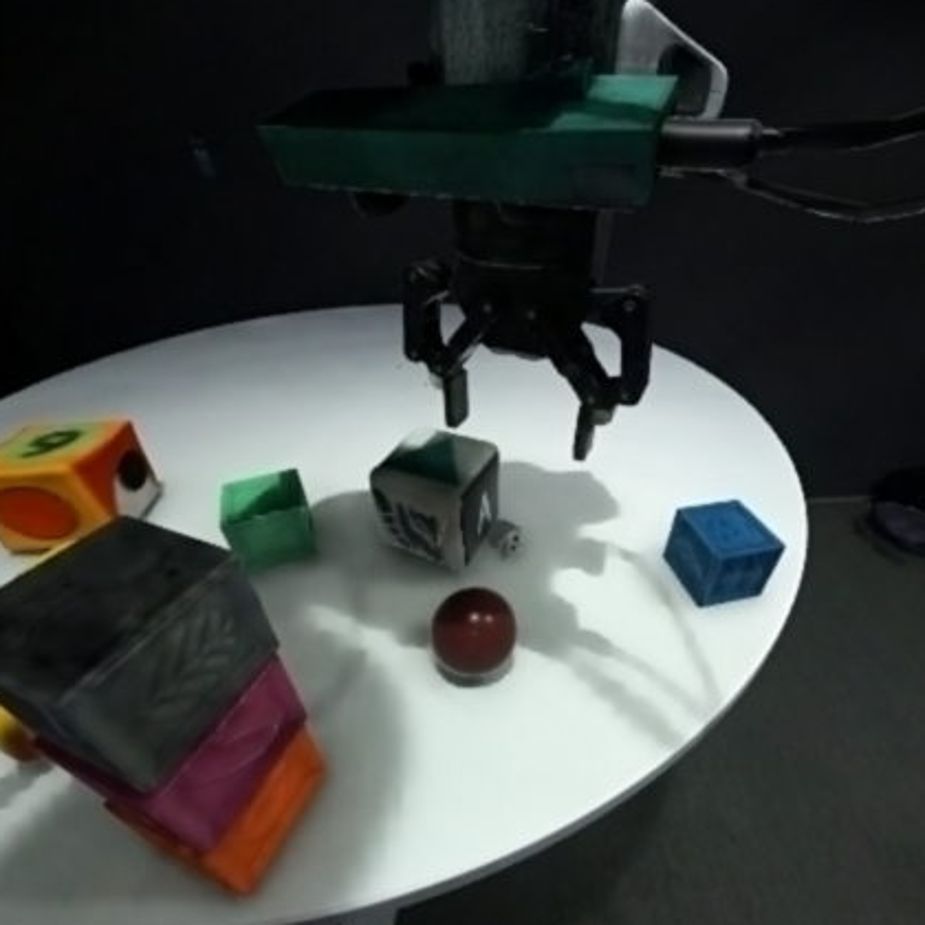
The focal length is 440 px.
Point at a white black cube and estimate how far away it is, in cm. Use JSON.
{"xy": [443, 507], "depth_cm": 31.1}
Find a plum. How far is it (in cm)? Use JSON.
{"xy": [487, 633], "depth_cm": 25.6}
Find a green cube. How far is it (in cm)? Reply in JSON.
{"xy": [258, 525], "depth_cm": 32.8}
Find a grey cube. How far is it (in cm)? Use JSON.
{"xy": [166, 613], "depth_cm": 12.6}
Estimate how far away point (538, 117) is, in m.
0.120
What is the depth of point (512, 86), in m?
0.133
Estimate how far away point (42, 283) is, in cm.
104.3
